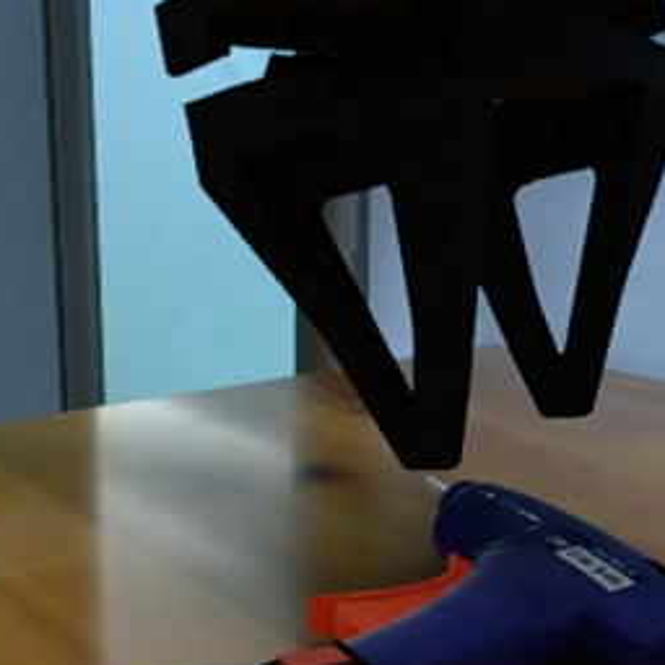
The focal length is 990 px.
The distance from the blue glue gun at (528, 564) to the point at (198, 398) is 250 mm.
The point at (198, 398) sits 428 mm from the camera.
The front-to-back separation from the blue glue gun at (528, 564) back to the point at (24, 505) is 109 mm.
